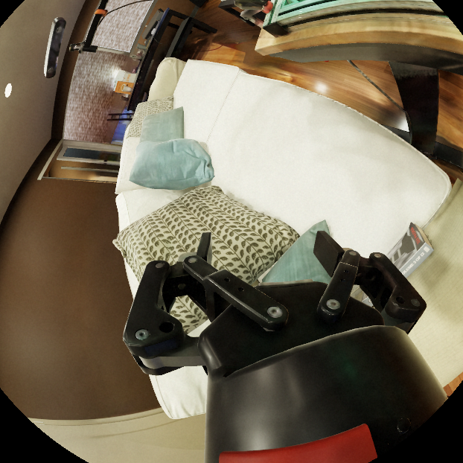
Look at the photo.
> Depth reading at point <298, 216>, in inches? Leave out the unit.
21.5
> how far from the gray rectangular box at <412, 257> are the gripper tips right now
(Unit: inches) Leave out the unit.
11.7
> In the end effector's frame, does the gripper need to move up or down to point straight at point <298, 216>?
down
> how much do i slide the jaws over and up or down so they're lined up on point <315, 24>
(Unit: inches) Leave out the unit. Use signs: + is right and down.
4.5, -11.6
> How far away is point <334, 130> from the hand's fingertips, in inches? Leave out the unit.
16.6
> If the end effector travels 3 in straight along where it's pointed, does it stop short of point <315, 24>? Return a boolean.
true
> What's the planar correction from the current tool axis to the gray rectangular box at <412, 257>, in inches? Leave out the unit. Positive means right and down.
11.2, 3.0
